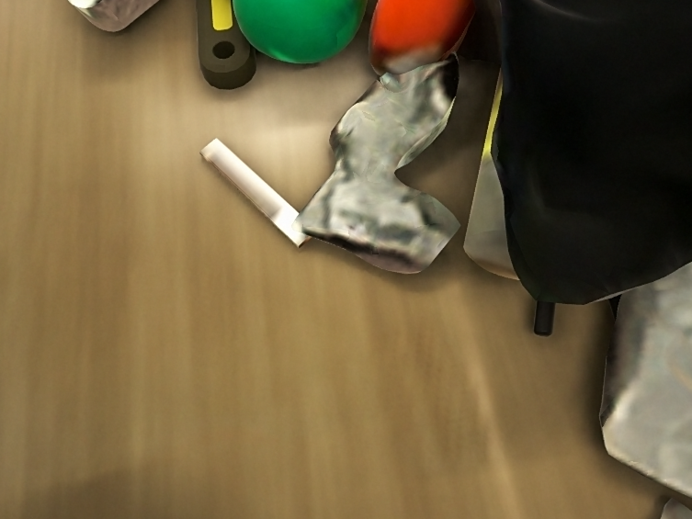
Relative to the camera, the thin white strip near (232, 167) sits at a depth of 9 inches.
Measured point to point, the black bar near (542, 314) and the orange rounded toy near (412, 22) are 5 inches apart.
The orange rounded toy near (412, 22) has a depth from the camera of 8 inches.
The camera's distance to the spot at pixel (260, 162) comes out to 9 inches.
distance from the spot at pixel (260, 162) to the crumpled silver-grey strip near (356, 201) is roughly 2 inches
